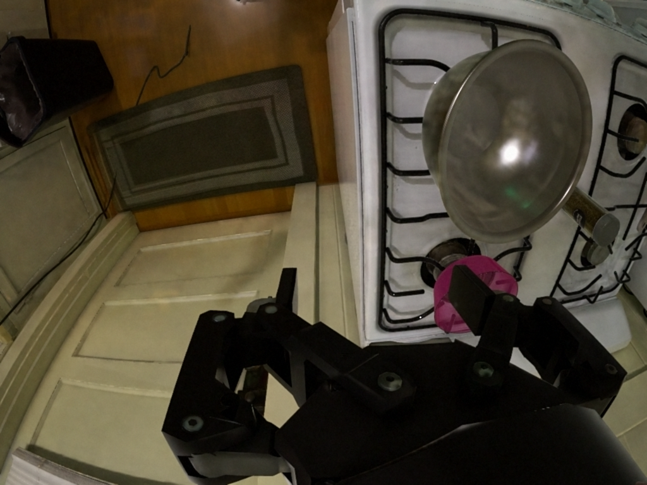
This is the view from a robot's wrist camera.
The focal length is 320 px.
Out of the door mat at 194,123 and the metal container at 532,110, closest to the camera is the metal container.
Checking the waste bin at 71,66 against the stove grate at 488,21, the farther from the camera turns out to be the waste bin.
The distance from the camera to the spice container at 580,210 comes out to 319 millimetres.
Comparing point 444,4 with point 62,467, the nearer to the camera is point 444,4.
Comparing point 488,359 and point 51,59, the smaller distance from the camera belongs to point 488,359.
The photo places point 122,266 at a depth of 1194 millimetres.
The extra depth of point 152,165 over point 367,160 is 910 millimetres.
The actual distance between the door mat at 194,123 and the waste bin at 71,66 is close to 580 millimetres.
